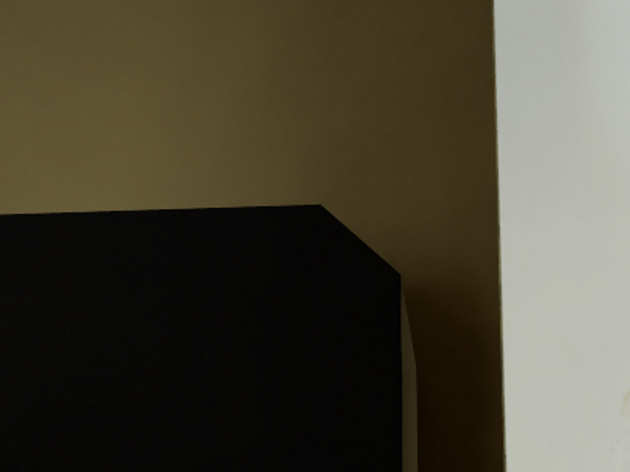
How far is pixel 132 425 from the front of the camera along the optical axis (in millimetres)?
829

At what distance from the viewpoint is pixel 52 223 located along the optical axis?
91.2 centimetres

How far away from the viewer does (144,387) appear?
0.841 metres

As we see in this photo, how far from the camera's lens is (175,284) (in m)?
0.875

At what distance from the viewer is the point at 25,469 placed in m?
0.825

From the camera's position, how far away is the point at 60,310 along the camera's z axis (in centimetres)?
87.8

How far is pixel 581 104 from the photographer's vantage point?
345 millimetres
